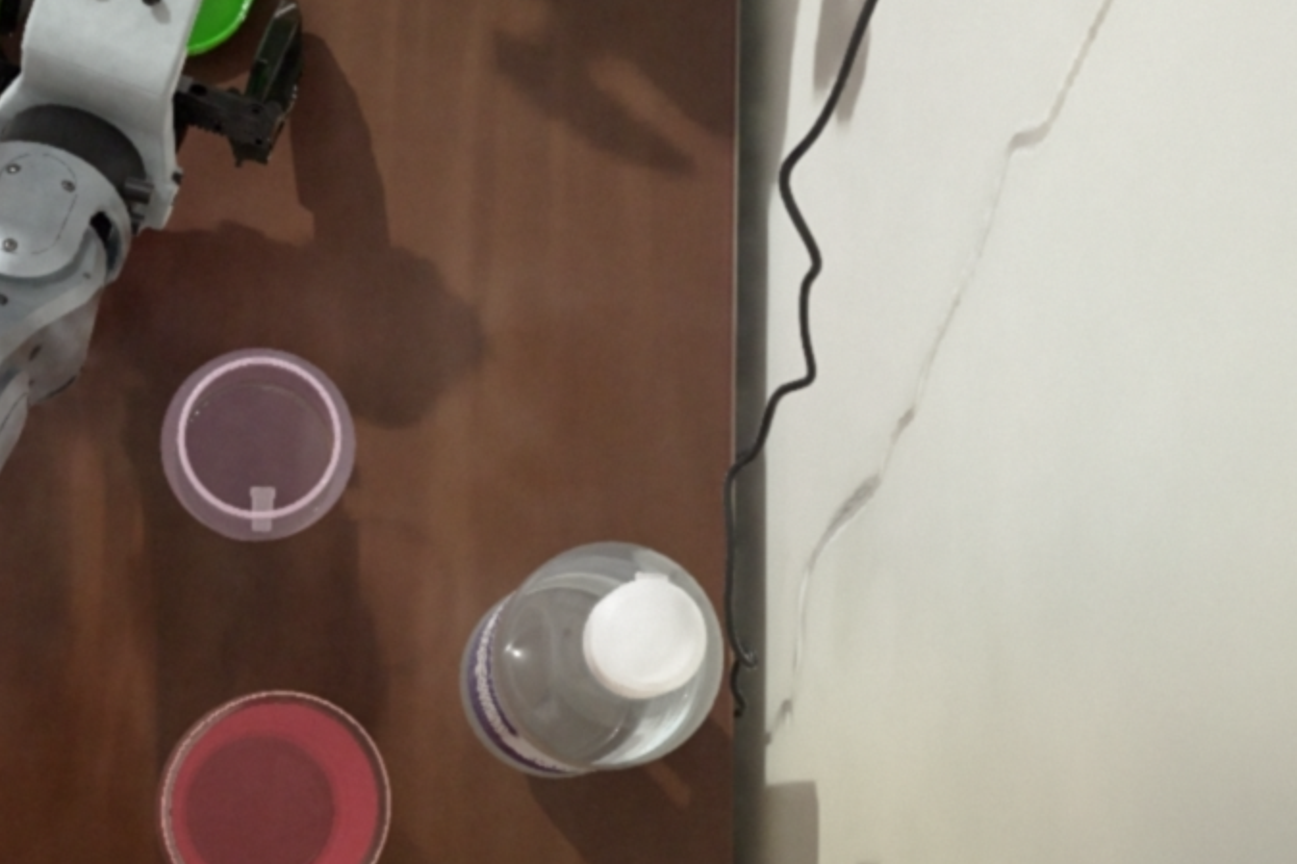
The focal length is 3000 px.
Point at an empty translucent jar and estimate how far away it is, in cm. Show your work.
Position in the image: (289, 416)
Edges: (190, 511), (326, 375)
Size in pixels = sqrt((326 - 190)**2 + (511 - 375)**2) = 192 px
True size ~ 6.4 cm
Depth = focal length * true size / size in pixels = 3000 * 6.4 / 192 = 100.0 cm
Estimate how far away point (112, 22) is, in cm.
93.1
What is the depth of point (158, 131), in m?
0.949
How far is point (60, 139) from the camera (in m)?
0.939
